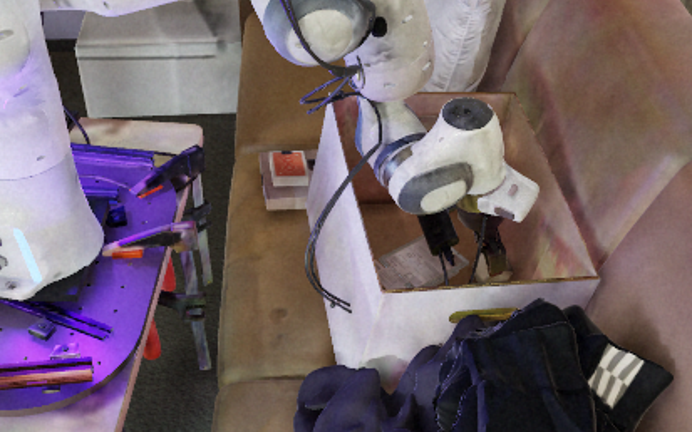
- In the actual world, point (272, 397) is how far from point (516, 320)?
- 442 millimeters
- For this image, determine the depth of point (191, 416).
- 1934 millimeters
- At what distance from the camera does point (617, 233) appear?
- 1307 millimeters
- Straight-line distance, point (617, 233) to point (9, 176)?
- 797 millimeters
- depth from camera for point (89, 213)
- 1122 millimeters
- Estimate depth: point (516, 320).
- 1132 millimeters
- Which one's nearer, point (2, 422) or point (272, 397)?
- point (2, 422)
